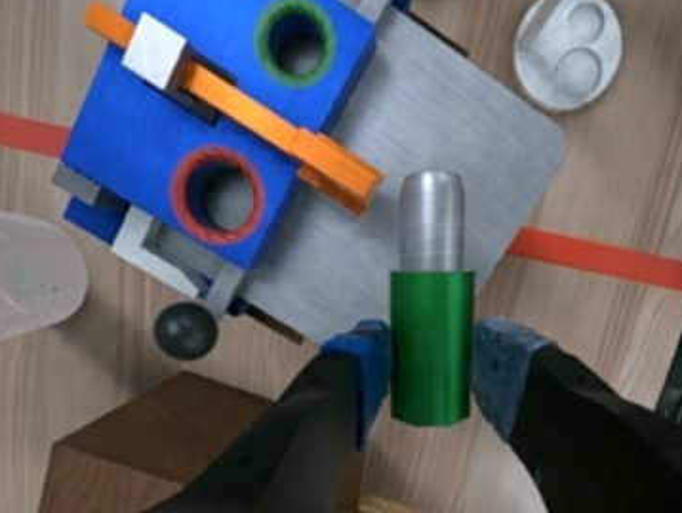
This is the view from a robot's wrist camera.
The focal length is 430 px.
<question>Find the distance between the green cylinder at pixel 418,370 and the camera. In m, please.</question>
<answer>about 0.102m</answer>
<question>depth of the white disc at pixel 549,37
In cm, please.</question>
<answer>about 28.1cm</answer>
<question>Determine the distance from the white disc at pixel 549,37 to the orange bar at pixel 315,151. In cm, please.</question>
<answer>about 22.3cm</answer>
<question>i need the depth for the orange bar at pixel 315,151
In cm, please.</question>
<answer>about 13.7cm</answer>
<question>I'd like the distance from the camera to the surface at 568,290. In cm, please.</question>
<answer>about 28.4cm</answer>
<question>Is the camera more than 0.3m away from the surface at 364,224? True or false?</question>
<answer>false</answer>
